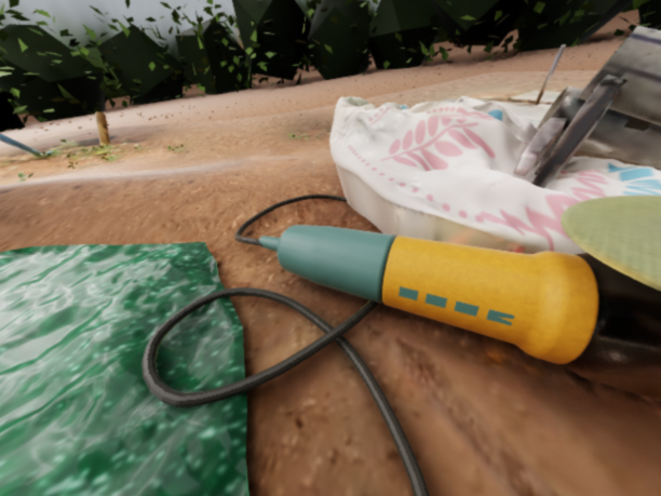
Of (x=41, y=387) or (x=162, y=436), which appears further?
(x=41, y=387)

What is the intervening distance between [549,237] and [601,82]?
0.682ft

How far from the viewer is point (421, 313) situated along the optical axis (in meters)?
0.151

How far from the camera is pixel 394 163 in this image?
0.246m

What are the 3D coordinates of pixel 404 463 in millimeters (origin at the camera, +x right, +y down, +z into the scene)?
(36, 101, 104)

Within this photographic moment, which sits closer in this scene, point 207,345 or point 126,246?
point 207,345

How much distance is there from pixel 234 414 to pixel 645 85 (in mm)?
441

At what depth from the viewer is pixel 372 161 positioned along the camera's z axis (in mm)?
256

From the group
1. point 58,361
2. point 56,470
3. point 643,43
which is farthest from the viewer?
point 643,43

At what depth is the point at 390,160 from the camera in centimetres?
25.1

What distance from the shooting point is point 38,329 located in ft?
0.618

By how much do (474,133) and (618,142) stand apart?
0.176 m

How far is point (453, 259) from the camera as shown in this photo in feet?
0.449

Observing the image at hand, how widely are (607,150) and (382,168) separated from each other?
0.291m

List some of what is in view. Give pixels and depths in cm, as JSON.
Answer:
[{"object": "angle grinder", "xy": [587, 313], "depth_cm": 10.2}]

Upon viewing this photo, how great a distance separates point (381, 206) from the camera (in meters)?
0.238

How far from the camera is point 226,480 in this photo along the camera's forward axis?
0.351ft

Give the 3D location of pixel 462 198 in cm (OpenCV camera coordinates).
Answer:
(11.5, -4.3, 18.5)
